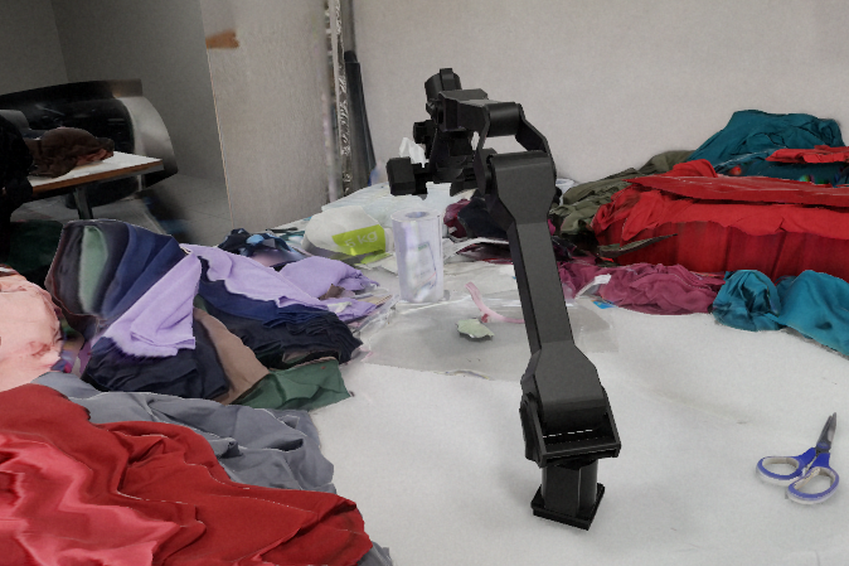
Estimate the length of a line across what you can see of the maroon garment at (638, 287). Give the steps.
Real size ≈ 9.0 cm
Opposite edges: (635, 311), (642, 263)
Size in the image = √((642 - 635)² + (311 - 263)²) = 49 px
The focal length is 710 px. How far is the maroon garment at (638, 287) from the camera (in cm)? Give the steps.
Depth = focal length · real size / size in the image = 710 · 9.0 / 49 = 130.4 cm
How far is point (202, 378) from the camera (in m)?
0.957
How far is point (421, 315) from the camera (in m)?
1.270
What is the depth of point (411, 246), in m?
1.286
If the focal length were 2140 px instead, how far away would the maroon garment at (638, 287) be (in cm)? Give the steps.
Depth = focal length · real size / size in the image = 2140 · 9.0 / 49 = 393.1 cm
